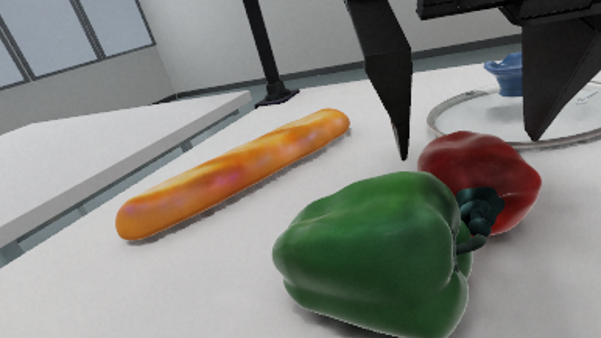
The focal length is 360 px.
camera to the orange brown baguette located at <223, 173> distance pls

34.4 centimetres.

If you measured straight from the spot at <13, 237> to the spot at <156, 212> with a ruler, what would you get?

Approximately 30.6 centimetres.

What is the distance between the orange brown baguette located at <223, 173> and the side table located at <17, 195>, measured point to point?

Somewhere around 44.6 centimetres.

Given 100 centimetres, is the side table located at <17, 195> nearer the camera than that? Return a boolean.

true

Find the distance between the spot at <89, 276> and the camera.

29.5 centimetres from the camera.

Between the spot at <206, 218> and the green bell pepper located at <349, 254>, which is further from where the shot was taken?

The spot at <206, 218> is deeper.

